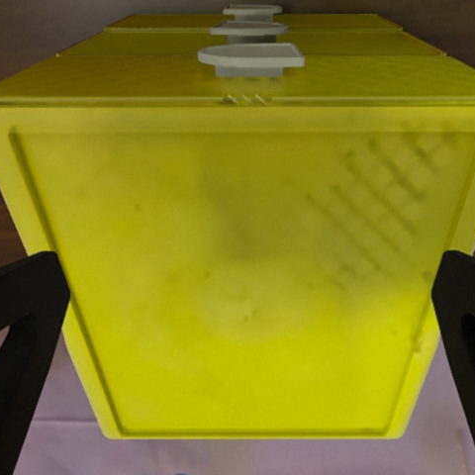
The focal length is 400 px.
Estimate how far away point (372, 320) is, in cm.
19.0
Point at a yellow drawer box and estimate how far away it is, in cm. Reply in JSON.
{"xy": [217, 177], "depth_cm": 14.7}
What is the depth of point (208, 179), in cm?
14.7
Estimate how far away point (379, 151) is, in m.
0.14
